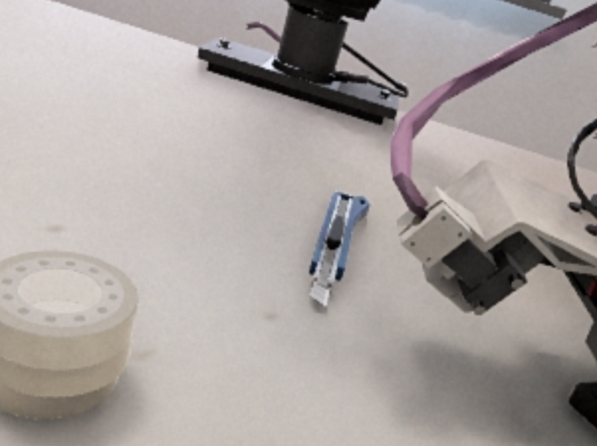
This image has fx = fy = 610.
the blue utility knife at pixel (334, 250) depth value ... 34 centimeters.
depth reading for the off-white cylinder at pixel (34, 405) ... 19 centimeters.
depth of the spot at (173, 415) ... 21 centimeters.
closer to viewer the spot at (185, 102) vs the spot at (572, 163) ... The spot at (572, 163).
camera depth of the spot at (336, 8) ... 62 centimeters.
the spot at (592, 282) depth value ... 23 centimeters.
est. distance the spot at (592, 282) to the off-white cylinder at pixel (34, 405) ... 20 centimeters.
